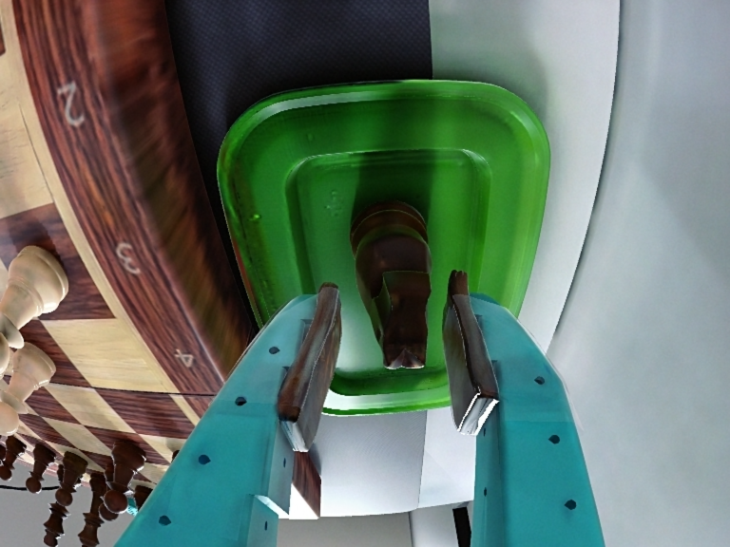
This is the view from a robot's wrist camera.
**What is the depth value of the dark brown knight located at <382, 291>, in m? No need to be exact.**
0.07 m

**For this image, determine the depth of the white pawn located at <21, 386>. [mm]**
68 mm

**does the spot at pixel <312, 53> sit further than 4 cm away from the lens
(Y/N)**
Y

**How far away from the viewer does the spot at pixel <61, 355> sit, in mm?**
79 mm

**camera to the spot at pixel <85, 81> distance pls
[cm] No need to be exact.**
4 cm

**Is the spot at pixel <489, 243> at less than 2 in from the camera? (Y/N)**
N

